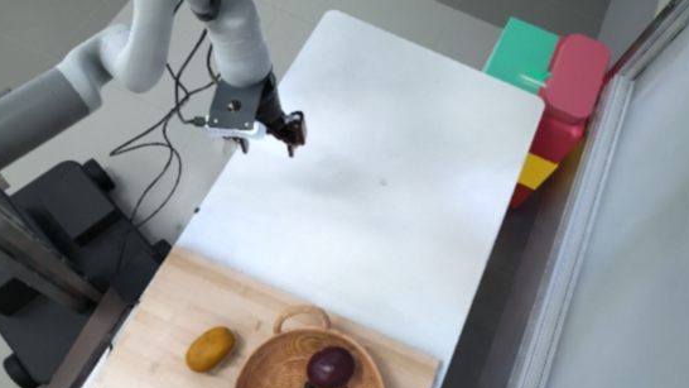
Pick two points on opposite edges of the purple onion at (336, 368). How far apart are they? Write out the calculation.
True size ≈ 8.6 cm
Edge pixels: (306, 365), (355, 371)
Size in pixels = √((355 - 306)² + (371 - 365)²) = 49 px
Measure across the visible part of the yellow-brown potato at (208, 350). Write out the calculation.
True size ≈ 9.6 cm
Edge pixels: (189, 367), (232, 331)
Size in pixels = √((232 - 189)² + (367 - 331)²) = 56 px
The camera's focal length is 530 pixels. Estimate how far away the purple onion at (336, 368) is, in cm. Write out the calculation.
Distance = focal length · true size / size in pixels = 530 · 8.6 / 49 = 93.0 cm
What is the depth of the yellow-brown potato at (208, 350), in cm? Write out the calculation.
Distance = focal length · true size / size in pixels = 530 · 9.6 / 56 = 90.9 cm
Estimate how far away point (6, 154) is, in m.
0.823
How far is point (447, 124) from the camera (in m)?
1.244
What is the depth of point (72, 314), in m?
1.422
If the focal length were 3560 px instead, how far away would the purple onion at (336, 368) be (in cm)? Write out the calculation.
Distance = focal length · true size / size in pixels = 3560 · 8.6 / 49 = 624.8 cm
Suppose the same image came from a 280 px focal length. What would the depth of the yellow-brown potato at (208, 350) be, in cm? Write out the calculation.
Distance = focal length · true size / size in pixels = 280 · 9.6 / 56 = 48.0 cm
